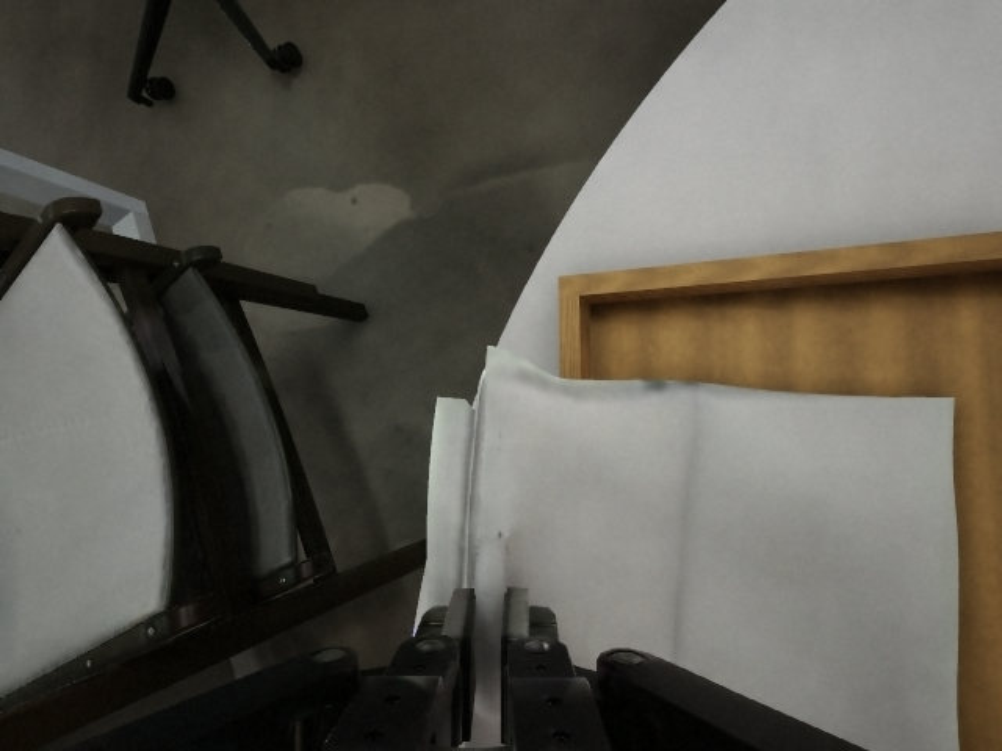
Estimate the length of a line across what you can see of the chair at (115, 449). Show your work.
True size ≈ 52.9 cm
Edge pixels: (3, 213), (217, 664)
Size in pixels = √((217 − 3)² + (664 − 213)²) = 499 px
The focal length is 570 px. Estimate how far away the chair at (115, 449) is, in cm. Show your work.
Distance = focal length × true size ÷ size in pixels = 570 × 52.9 ÷ 499 = 60.4 cm
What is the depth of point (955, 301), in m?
0.184
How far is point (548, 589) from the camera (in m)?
0.172
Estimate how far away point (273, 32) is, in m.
1.325
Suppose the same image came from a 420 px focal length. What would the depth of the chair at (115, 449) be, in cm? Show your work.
Distance = focal length × true size ÷ size in pixels = 420 × 52.9 ÷ 499 = 44.5 cm
